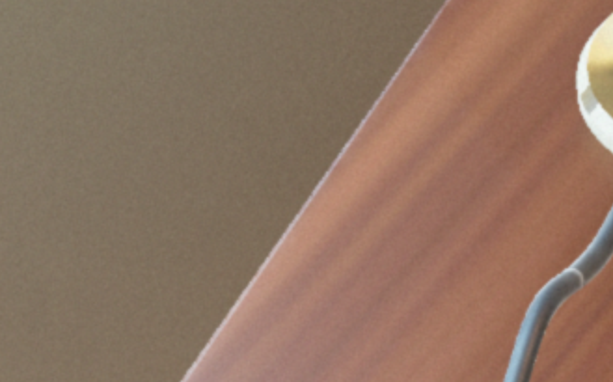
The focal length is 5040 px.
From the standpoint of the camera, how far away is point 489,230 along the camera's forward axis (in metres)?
0.94

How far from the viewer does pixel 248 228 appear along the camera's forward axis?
2.15 metres

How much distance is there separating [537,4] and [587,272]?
111mm

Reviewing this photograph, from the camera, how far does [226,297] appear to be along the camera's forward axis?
2.12 meters

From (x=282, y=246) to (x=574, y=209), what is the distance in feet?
0.18

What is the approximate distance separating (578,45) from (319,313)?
0.09 m

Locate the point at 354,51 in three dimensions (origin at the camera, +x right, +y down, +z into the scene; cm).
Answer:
(2.2, -6.2, 224.6)

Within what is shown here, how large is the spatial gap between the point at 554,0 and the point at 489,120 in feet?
0.13

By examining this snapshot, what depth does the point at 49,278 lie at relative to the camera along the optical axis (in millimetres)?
2133

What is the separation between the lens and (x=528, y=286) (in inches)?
36.34

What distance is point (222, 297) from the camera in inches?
83.29

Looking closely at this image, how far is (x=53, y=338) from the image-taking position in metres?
2.10

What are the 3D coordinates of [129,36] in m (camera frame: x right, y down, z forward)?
(-0.080, -0.070, 2.266)

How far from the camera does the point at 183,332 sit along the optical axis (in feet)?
6.89

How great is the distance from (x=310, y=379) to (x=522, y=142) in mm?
78

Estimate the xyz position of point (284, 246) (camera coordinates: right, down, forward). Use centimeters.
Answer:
(-0.4, 1.0, 93.7)

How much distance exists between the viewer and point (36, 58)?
7.407ft
